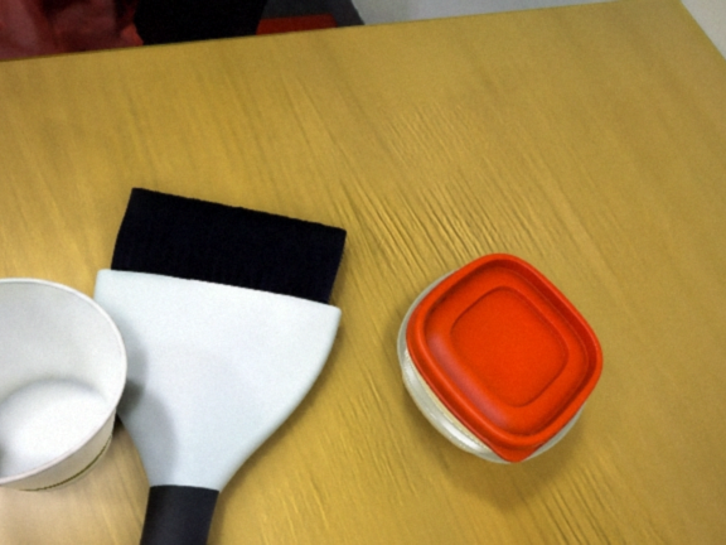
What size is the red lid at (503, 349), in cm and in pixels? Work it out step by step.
Physical size ≈ 11.3 cm
Edge pixels: (437, 284), (572, 418)
Apparent size = √((572 − 437)² + (418 − 284)²) = 190 px
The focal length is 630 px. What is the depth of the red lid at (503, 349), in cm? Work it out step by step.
Depth = focal length × physical size ÷ apparent size = 630 × 11.3 ÷ 190 = 37.5 cm
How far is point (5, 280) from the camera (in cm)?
28.0
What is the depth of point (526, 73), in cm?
63.8
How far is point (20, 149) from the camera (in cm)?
42.2
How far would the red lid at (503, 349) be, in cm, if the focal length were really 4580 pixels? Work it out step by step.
Depth = focal length × physical size ÷ apparent size = 4580 × 11.3 ÷ 190 = 272.4 cm
